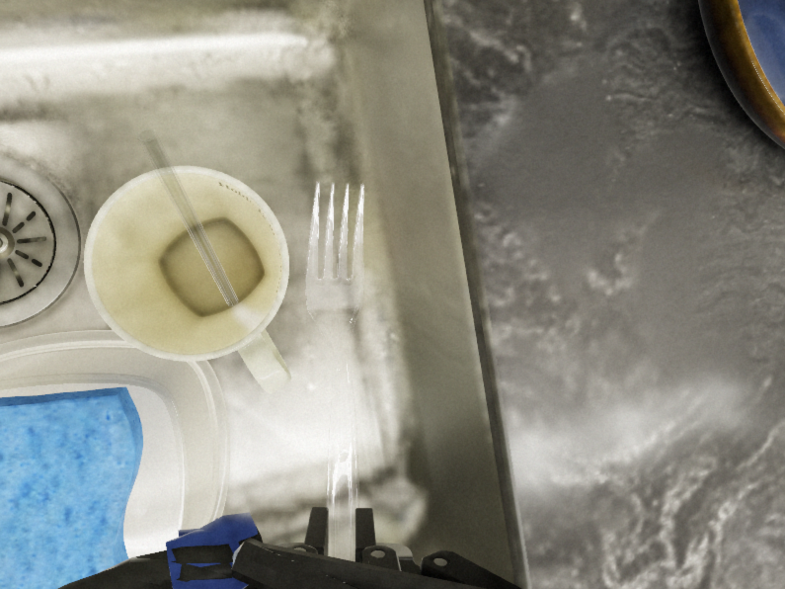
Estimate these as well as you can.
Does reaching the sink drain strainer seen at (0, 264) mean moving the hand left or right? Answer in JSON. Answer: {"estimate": "left"}
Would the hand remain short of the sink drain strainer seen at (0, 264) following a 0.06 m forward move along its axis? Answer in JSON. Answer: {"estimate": true}
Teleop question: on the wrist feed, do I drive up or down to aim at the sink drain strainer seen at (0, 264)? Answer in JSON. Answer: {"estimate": "up"}
